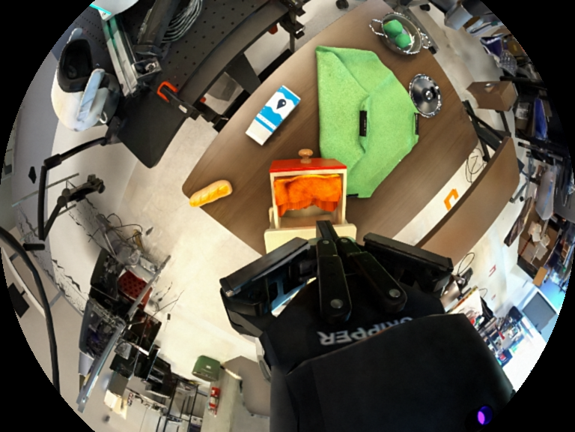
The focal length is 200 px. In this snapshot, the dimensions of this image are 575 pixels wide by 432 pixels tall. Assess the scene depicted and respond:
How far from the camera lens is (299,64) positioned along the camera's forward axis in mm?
291

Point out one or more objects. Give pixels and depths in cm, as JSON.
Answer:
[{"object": "bread loaf", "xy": [214, 194], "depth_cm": 36.9}, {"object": "green cloth", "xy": [361, 119], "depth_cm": 32.6}, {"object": "blue white milk carton", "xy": [278, 109], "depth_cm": 29.3}, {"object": "silver lid", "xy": [428, 96], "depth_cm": 29.0}]

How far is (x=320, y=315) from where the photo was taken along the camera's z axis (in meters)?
0.07

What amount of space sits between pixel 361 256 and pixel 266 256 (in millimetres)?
50

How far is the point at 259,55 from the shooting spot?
0.81 m

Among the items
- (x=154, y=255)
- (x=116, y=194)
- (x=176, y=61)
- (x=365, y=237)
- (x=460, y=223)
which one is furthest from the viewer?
(x=154, y=255)

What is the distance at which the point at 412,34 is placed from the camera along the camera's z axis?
23.5 cm

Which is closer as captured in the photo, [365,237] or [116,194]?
[365,237]

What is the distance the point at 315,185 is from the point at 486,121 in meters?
1.76

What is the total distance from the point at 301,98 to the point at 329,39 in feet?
0.46

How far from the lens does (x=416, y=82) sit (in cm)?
29.0

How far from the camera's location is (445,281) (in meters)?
0.08

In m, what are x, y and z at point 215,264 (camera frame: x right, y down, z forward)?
(-0.516, 0.348, 1.346)

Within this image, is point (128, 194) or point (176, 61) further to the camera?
point (128, 194)

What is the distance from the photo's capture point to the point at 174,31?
0.712ft

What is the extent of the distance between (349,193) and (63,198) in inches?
22.77

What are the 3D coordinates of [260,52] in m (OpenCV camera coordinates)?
(-0.142, -0.874, 0.807)

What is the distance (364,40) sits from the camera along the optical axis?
0.26 m
